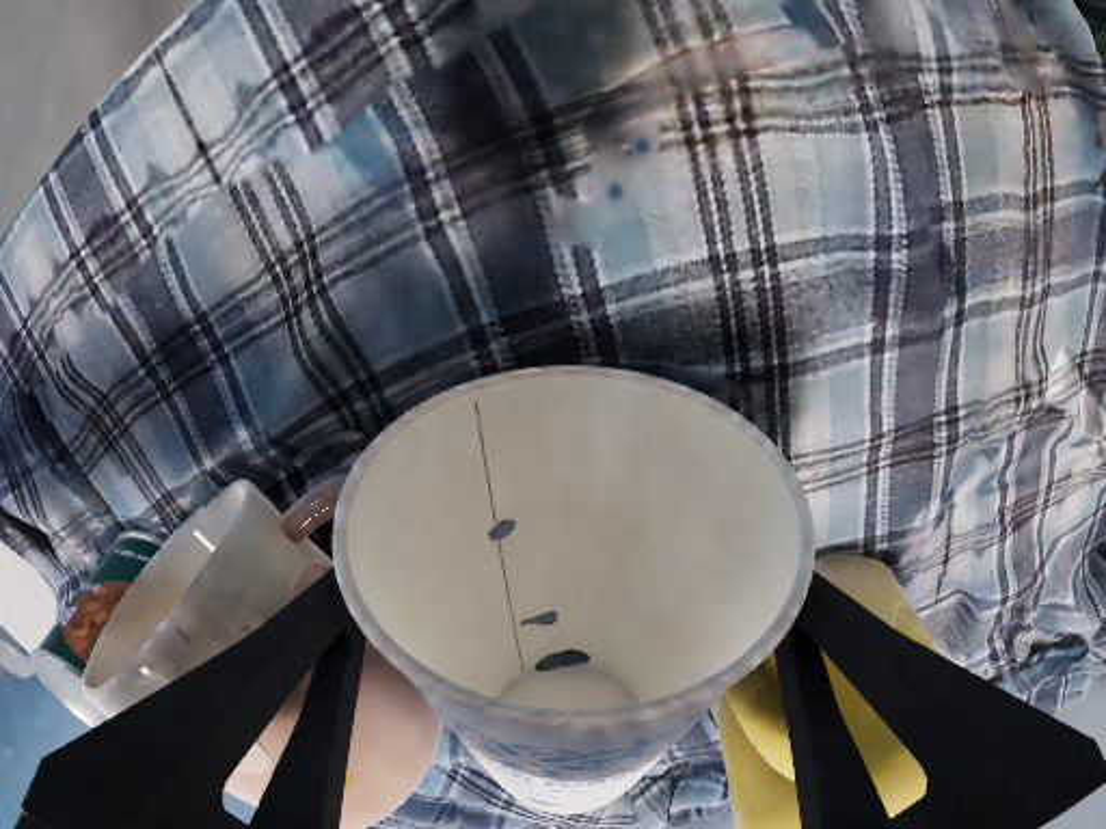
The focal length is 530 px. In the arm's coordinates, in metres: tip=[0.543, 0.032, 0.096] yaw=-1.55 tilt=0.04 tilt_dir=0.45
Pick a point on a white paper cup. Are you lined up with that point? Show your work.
White paper cup: pixel (703, 540)
Going straight down, the gripper lands at: (569, 468)
Offset right in the image ≈ 0.035 m
Offset up in the image ≈ -0.009 m
Image right, in the arm's axes = (cos(yaw), sin(yaw)) = (cos(-1.55), sin(-1.55)) = (0.021, -1.000)
Image up, in the arm's axes = (-sin(yaw), cos(yaw)) = (1.000, 0.021)
Move = offset right × image right + offset up × image up = 0.035 × (0.021, -1.000) + (-0.009) × (1.000, 0.021) = (-0.008, -0.035) m
Goal = tip + move = (0.543, 0.032) + (-0.008, -0.035) = (0.535, -0.003) m
Length of the move = √((-0.008)² + (-0.035)²) = 0.036 m
Lined up (within 0.02 m)? 0.036 ≥ 0.02, so no
